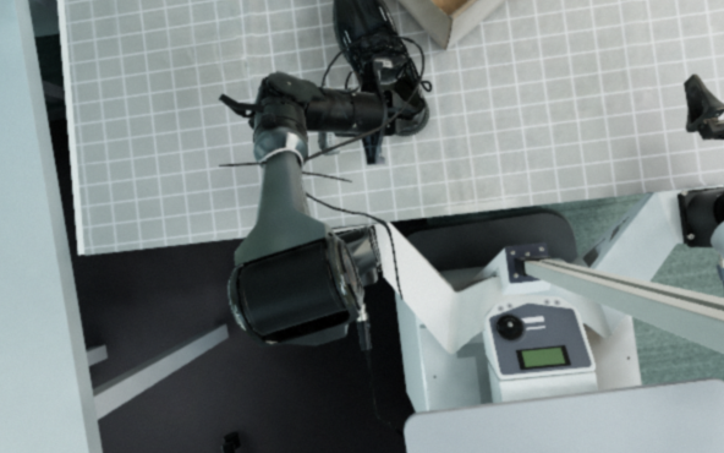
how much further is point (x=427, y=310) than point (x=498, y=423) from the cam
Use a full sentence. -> Compared with point (x=498, y=423), point (x=427, y=310) is farther from the lens by 12.1 centimetres.
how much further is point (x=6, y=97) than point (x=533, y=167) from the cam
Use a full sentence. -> Compared with point (x=533, y=167), point (x=6, y=97) is farther from the lens by 12.5 centimetres.
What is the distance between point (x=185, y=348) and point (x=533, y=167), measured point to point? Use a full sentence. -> A straight line from point (x=185, y=348) to point (x=533, y=167) would be 110.5 centimetres long.
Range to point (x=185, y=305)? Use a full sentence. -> Along the camera's viewing axis, point (x=185, y=305) is 162.5 centimetres out.
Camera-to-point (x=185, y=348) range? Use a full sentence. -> Relative to the camera, point (x=185, y=348) sits at a depth of 133.0 centimetres.
